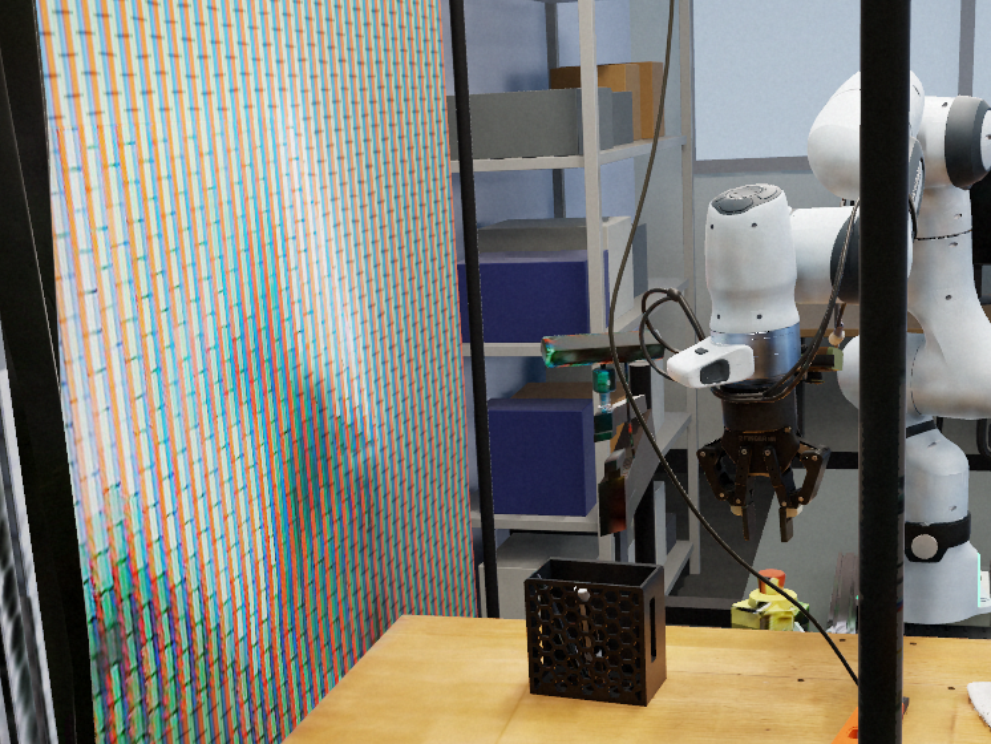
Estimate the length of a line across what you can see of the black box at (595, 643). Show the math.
Actual size ≈ 15.6 cm
Edges: (595, 559), (595, 701)
Apparent size = 701 - 559 = 142 px
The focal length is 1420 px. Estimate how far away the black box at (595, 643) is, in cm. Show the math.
Distance = focal length · actual size / apparent size = 1420 · 15.6 / 142 = 156.0 cm
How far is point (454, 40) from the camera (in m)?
2.671
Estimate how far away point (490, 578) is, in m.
2.964
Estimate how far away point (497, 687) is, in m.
1.594
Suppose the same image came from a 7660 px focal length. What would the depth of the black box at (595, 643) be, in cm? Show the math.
Distance = focal length · actual size / apparent size = 7660 · 15.6 / 142 = 841.5 cm
